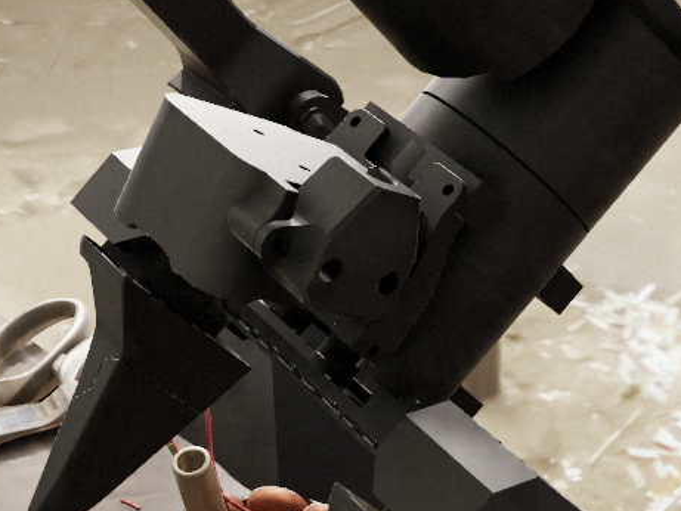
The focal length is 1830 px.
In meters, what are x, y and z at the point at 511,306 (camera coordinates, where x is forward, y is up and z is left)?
(0.464, -0.013, -0.043)

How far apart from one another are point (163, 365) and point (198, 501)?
0.761ft

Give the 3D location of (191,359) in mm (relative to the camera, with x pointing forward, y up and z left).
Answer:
(518, -29, 42)

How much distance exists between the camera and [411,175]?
455 millimetres

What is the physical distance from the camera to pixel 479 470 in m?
0.402

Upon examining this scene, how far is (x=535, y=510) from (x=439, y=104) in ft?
0.376

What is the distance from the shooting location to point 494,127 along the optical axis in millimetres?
452

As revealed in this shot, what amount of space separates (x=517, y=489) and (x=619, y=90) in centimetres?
11.1

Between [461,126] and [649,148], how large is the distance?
0.050m

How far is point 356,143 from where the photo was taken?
46.6 centimetres

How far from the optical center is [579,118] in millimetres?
451

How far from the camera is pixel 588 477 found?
7.595 feet

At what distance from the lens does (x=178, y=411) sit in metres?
0.522

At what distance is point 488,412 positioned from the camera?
7.914 feet

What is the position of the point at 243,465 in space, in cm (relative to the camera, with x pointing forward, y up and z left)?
(116.8, -13.4, 6.2)

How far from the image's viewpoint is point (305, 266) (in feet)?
1.308
